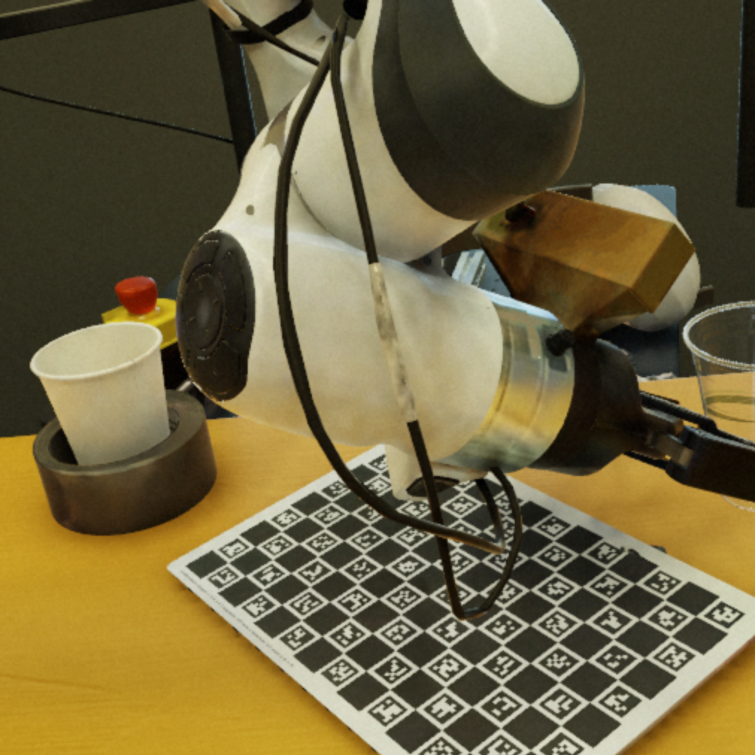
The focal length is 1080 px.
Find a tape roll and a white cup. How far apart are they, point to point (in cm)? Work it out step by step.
Tape roll: at (143, 502), depth ≈ 71.9 cm
White cup: at (111, 390), depth ≈ 70.8 cm
Offset in the image plane ≈ 7.6 cm
Depth offset = 71.9 - 70.8 = 1.1 cm
Straight-line distance = √(offset in the image plane² + depth offset²) = √(7.6² + 1.1²) = 7.7 cm
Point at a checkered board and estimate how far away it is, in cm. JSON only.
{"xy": [461, 697], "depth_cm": 53.3}
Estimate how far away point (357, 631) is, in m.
0.587
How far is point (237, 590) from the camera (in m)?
0.636
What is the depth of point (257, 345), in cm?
43.4
